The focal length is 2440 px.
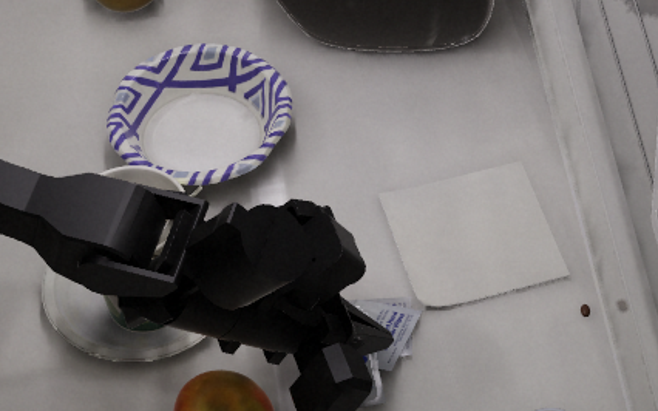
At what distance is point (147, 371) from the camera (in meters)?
1.86

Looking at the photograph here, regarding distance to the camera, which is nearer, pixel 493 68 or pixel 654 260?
pixel 654 260

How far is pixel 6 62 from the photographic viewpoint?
208.0 centimetres

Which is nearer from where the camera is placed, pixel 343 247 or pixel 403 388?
pixel 343 247

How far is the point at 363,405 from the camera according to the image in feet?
6.00

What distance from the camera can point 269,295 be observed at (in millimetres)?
1725

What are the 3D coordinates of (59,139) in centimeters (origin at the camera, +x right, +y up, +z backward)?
(-22.4, 5.5, -202.0)

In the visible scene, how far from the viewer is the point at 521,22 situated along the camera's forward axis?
207.6cm

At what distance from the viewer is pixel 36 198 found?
1687 mm

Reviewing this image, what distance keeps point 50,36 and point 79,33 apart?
0.03 metres

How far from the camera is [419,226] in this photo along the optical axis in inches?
76.26

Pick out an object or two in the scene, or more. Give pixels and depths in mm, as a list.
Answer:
- red apple (226,410): 1772 mm
- white napkin (450,217): 1941 mm
- plate (193,122): 2022 mm

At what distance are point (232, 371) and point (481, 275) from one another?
0.756 ft

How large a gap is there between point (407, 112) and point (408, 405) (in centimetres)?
29.6

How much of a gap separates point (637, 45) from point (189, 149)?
0.47m

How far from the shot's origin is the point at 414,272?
1.91 metres

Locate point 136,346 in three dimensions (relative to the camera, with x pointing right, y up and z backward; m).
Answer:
(-0.148, -0.109, -1.876)

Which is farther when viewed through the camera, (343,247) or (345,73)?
(345,73)
